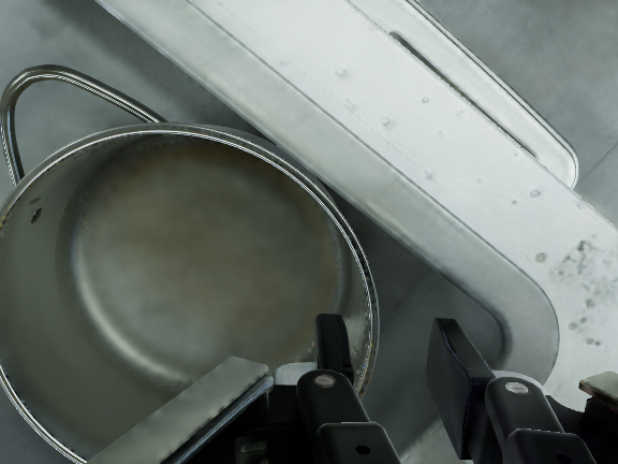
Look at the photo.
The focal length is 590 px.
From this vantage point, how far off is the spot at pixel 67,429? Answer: 20.5 cm
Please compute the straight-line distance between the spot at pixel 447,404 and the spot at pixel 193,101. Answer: 14.7 cm
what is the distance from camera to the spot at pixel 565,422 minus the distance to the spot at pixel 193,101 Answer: -10.3 cm
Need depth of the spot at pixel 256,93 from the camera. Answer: 16.1 cm
